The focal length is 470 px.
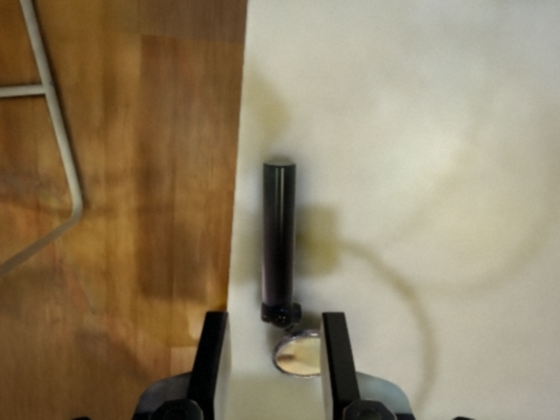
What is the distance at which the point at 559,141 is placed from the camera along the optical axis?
177 millimetres

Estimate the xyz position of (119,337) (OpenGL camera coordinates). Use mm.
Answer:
(-352, -280, -1040)

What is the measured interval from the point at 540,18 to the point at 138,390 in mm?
1109

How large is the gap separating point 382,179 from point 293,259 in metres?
0.047

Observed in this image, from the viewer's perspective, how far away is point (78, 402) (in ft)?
3.574

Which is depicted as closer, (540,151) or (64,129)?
(540,151)

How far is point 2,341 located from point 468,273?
1.128 m

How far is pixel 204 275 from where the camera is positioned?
99.5cm

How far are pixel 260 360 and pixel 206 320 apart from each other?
0.076 m

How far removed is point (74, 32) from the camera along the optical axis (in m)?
0.863

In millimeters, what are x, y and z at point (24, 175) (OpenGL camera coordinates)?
(-505, 68, -940)

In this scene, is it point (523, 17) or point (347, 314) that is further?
point (347, 314)

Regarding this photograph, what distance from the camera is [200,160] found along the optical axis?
0.926 meters

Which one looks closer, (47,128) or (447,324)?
(447,324)

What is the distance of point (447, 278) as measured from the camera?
194 mm

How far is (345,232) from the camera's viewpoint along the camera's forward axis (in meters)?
0.189

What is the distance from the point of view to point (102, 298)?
101.4 centimetres
